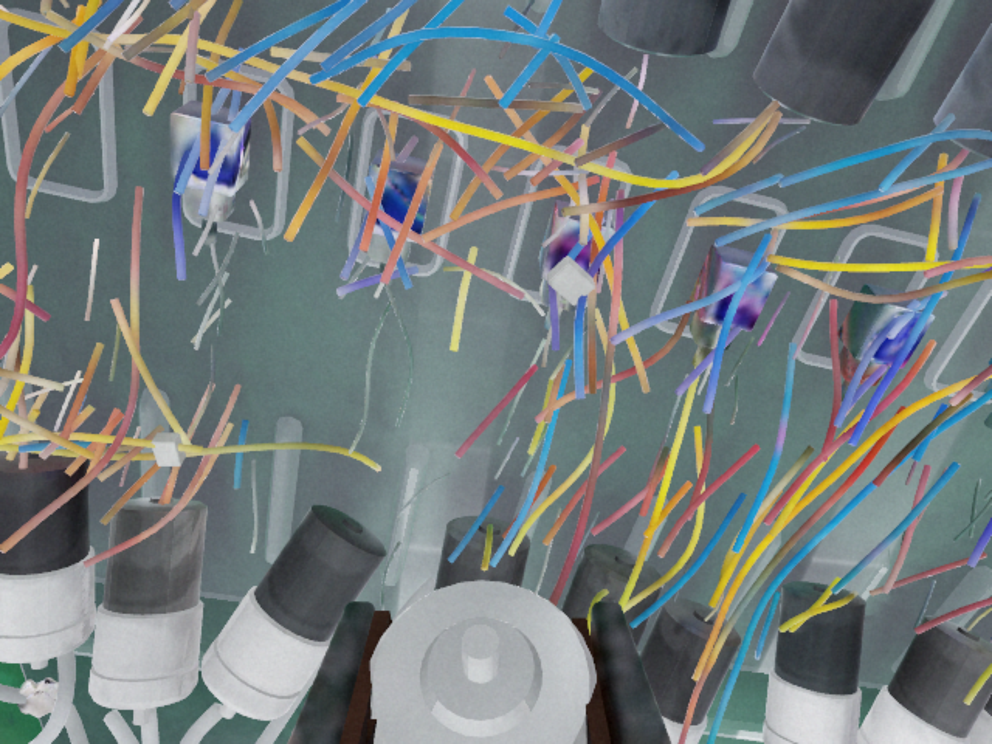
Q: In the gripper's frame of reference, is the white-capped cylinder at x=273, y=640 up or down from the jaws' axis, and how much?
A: down by 49 mm
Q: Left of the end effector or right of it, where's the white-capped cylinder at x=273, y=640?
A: left
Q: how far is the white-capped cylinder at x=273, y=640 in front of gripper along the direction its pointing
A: 76 mm
